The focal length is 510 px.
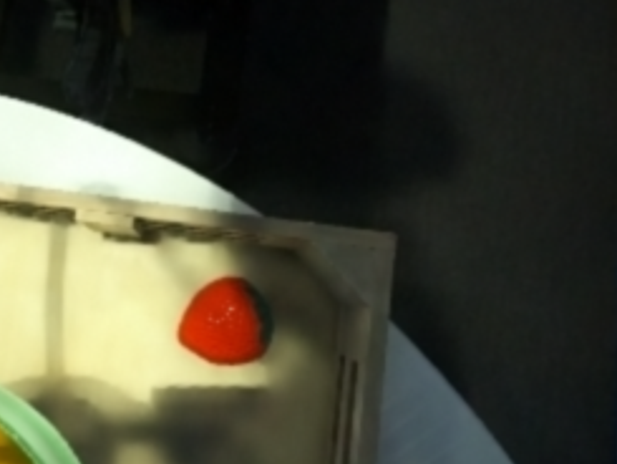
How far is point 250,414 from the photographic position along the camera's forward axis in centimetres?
29.2

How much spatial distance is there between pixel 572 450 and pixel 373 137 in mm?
654

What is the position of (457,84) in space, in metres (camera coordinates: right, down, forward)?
(0.255, -0.294, 1.183)

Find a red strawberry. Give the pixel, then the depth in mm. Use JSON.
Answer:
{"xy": [212, 324], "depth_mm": 255}

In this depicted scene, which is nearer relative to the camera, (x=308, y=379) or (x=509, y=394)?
(x=308, y=379)

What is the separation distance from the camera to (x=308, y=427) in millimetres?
298

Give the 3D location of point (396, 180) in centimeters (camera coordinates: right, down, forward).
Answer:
(14.0, -10.2, 113.3)

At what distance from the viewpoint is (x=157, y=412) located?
0.280 metres

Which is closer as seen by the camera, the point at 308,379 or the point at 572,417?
the point at 308,379

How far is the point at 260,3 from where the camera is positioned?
111.4cm

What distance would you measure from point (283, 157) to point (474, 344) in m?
0.492

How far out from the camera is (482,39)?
1.205 meters

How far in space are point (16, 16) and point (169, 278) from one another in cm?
103.1

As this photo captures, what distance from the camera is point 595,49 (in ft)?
4.100

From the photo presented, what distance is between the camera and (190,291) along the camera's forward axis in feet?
0.956

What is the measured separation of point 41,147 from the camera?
285mm
